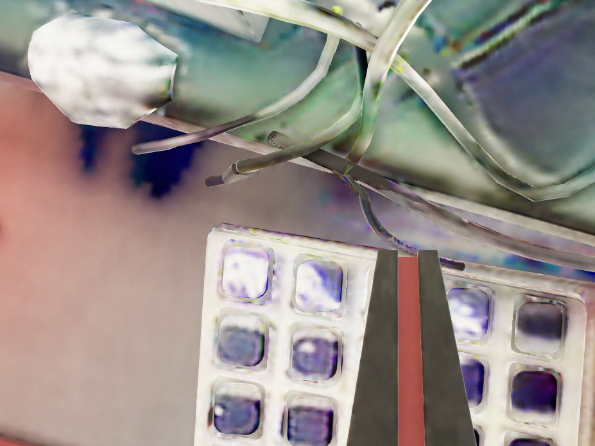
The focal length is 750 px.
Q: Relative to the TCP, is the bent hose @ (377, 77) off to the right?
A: no
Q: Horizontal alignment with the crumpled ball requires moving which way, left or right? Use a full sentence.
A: To reach the crumpled ball, the hand has to go left.
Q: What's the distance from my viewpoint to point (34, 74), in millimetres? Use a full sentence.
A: The estimated depth of point (34, 74) from the camera is 317 millimetres.
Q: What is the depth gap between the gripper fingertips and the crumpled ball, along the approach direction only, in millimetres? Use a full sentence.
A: Along where the gripper points, the separation between its tips and the crumpled ball is 166 millimetres.
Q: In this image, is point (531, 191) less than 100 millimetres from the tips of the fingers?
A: no
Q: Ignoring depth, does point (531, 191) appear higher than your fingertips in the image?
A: Yes.
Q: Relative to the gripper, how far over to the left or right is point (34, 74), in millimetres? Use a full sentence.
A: The arm's lateral step to align the jaws with point (34, 74) is 157 millimetres left.
